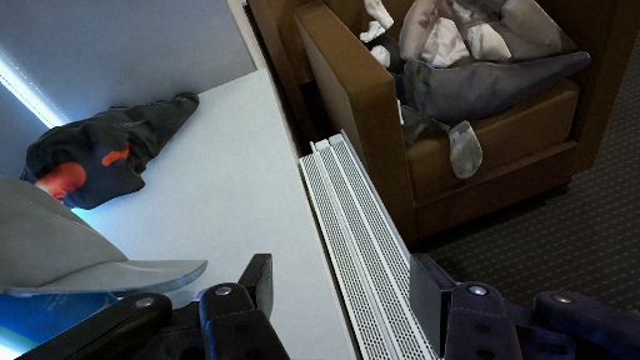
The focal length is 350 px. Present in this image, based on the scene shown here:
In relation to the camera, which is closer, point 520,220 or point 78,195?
point 78,195

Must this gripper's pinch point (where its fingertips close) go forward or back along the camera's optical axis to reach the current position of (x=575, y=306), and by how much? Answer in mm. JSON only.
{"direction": "back", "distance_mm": 59}

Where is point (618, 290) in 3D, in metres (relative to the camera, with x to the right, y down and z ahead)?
(0.816, 0.303, 0.969)

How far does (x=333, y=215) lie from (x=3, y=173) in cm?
53.4

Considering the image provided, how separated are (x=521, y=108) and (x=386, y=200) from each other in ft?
1.384

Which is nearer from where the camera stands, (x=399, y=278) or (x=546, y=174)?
(x=399, y=278)

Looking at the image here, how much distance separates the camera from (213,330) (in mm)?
66

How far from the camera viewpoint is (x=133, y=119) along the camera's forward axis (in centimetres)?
67.4

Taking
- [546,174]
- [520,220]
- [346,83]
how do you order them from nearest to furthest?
1. [346,83]
2. [546,174]
3. [520,220]

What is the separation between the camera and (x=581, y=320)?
0.079 meters

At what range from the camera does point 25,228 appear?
25.2 cm

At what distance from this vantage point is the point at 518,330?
0.284ft

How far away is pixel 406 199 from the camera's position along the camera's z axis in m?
0.997

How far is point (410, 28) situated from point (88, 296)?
966 mm

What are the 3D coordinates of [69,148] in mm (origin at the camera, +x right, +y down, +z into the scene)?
(-387, -49, 546)

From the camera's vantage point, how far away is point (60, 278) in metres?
0.255

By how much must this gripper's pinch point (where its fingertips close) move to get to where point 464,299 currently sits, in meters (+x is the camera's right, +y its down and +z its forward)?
(0.027, -0.009, -0.055)

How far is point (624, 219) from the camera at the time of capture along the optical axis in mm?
1098

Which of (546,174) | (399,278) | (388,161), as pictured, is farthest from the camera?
(546,174)

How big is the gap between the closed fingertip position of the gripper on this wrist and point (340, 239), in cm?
46.3

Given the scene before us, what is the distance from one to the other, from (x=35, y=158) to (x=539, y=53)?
1065 millimetres

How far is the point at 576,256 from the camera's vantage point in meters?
1.061

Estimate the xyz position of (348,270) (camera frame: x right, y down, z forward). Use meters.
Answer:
(0.044, 0.142, 0.555)

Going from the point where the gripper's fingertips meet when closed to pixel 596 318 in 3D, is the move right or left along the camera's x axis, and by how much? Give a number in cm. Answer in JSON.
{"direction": "right", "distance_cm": 5.2}

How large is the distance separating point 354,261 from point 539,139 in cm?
75.1

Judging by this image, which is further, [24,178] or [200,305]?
[24,178]
